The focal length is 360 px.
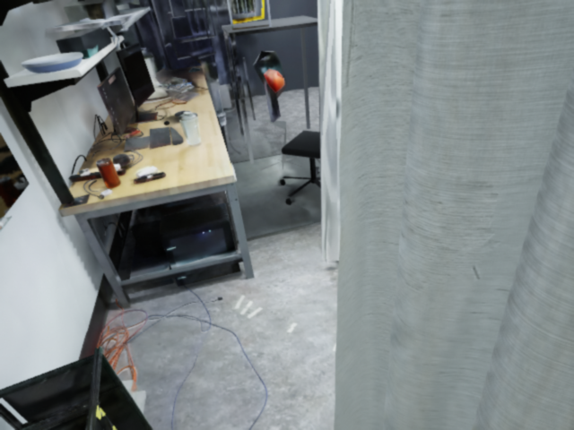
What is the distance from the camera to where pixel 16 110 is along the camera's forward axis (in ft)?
5.297

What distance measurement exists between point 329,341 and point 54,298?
138.2cm

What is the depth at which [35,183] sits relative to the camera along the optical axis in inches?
67.80

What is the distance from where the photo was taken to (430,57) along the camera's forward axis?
0.961 feet

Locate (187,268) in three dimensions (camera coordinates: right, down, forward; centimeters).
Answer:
(-62.6, 33.7, 227.4)

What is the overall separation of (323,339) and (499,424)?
1.739m

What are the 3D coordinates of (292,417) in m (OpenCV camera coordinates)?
(0.026, 0.917, 1.625)

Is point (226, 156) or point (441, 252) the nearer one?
point (441, 252)

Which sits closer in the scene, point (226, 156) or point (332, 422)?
point (332, 422)

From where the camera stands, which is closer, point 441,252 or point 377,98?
point 441,252

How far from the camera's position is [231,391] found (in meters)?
1.759

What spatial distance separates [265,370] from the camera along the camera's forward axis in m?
1.837

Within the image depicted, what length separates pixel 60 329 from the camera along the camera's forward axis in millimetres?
1700

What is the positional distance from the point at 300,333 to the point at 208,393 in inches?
22.06

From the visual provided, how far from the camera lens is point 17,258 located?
1484 mm

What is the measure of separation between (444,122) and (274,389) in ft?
5.649

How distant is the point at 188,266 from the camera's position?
7.505 ft
